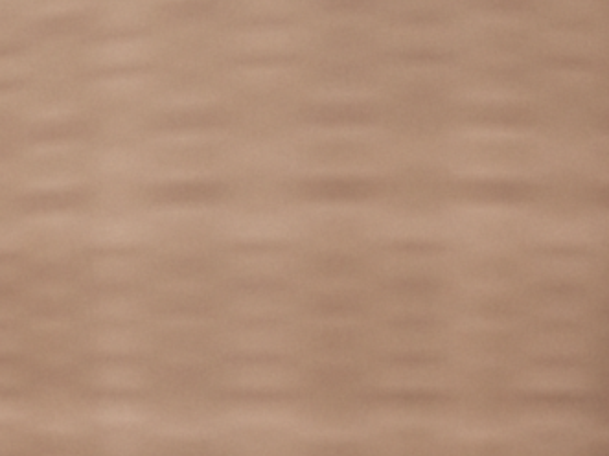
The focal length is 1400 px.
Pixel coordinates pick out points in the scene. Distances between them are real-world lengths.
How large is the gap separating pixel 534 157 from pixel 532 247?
27 millimetres

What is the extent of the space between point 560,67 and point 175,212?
0.401ft

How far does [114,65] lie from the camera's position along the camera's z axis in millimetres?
429

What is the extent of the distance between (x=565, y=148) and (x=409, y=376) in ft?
0.270

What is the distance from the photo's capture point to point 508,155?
41.1 cm

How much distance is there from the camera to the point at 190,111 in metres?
0.419

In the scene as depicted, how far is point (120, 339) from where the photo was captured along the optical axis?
1.390ft

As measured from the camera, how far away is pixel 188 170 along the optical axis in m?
0.418

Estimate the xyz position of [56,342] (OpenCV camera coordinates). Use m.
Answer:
(-0.077, 0.036, 0.434)

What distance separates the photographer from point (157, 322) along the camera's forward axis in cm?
41.9

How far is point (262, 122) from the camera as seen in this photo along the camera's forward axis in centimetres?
41.4

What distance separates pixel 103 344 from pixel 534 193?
0.138 meters

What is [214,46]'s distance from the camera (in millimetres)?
419

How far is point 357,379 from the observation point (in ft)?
1.342

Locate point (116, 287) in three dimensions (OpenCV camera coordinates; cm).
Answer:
(-5.6, 1.8, 42.3)

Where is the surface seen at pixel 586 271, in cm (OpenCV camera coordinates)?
(8.5, 1.3, 41.6)
